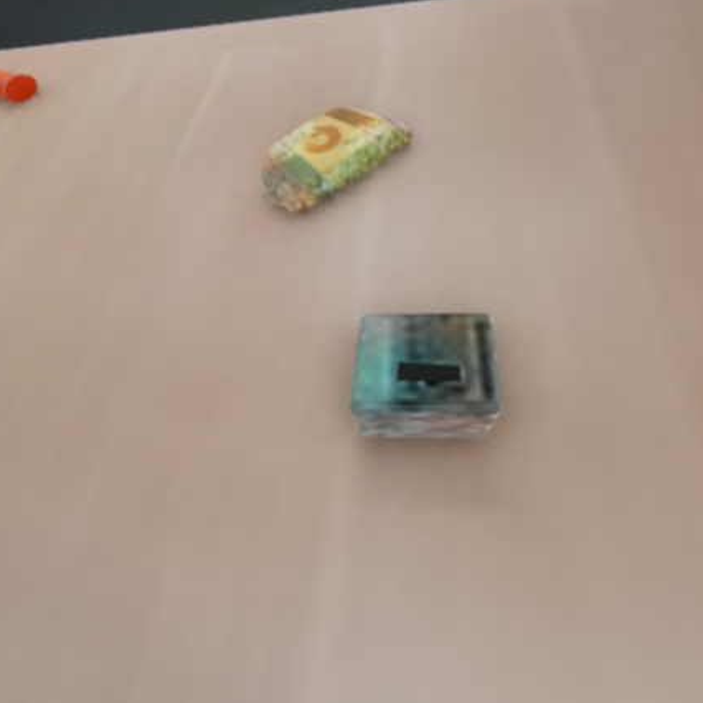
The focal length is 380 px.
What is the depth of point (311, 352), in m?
0.12
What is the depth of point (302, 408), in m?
0.11
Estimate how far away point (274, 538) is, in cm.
9.1
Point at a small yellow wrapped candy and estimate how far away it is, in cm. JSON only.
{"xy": [297, 155], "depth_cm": 14.5}
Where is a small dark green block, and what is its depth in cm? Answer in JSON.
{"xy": [428, 350], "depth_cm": 8.8}
